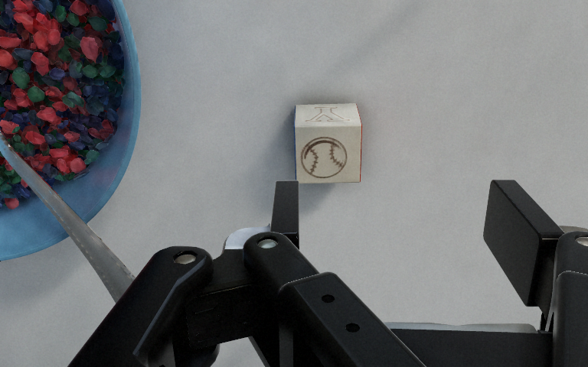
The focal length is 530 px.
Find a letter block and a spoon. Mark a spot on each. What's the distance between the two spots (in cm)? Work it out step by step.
Letter block: pixel (338, 129), depth ≈ 23.9 cm
Spoon: pixel (119, 271), depth ≈ 19.5 cm
Offset in the image plane ≈ 10.1 cm
Depth offset = 23.9 − 19.5 = 4.4 cm
Total distance = √(offset in the image plane² + depth offset²) = √(10.1² + 4.4²) = 11.0 cm
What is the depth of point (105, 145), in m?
0.230
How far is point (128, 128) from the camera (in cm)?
20.9
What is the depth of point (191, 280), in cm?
11.0
